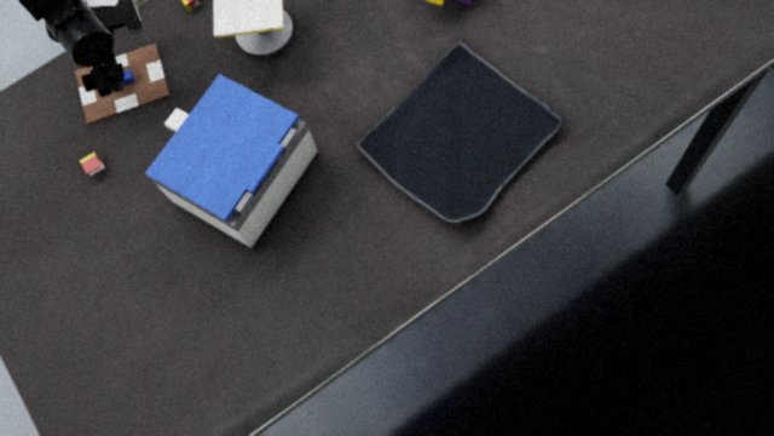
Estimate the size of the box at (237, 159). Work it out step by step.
Real size ≈ 20.2 cm
Edges: (167, 118), (290, 190)
Size in the image = √((290 − 167)² + (190 − 118)²) = 143 px
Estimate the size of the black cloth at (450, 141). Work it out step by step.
Real size ≈ 24.5 cm
Edges: (405, 193), (508, 78)
Size in the image = √((508 − 405)² + (193 − 78)²) = 154 px
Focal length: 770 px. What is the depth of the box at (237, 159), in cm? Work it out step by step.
Depth = focal length × real size ÷ size in the image = 770 × 20.2 ÷ 143 = 108.8 cm
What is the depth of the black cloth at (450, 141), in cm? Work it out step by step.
Depth = focal length × real size ÷ size in the image = 770 × 24.5 ÷ 154 = 122.5 cm
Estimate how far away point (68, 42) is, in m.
1.027
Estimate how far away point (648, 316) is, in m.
1.791
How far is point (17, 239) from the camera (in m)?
1.182
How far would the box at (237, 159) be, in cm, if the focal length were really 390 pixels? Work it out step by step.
Depth = focal length × real size ÷ size in the image = 390 × 20.2 ÷ 143 = 55.1 cm
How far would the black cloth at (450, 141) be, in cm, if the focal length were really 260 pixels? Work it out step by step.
Depth = focal length × real size ÷ size in the image = 260 × 24.5 ÷ 154 = 41.4 cm
